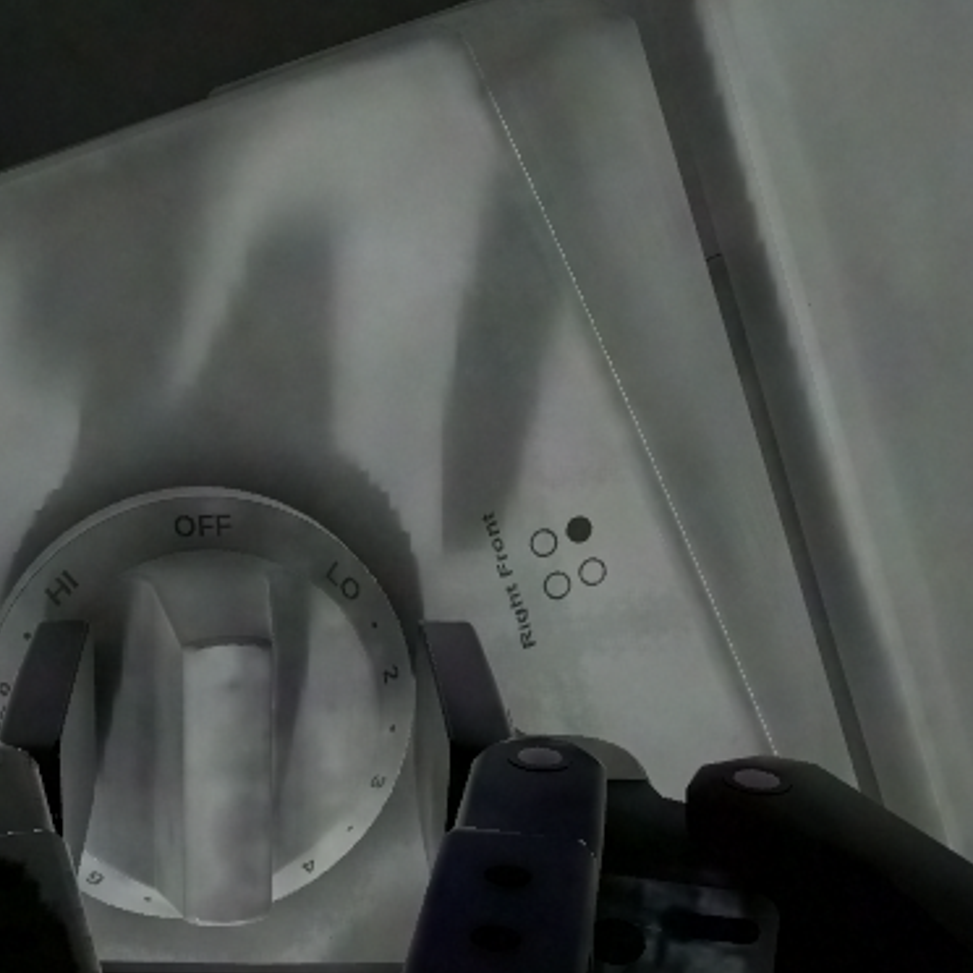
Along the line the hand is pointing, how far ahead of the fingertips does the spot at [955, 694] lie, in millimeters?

69 millimeters

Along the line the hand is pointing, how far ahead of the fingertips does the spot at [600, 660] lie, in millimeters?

21 millimeters

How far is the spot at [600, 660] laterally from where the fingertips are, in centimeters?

4.5 centimeters right

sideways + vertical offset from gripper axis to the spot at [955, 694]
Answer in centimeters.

11.2 centimeters right / 2.9 centimeters down

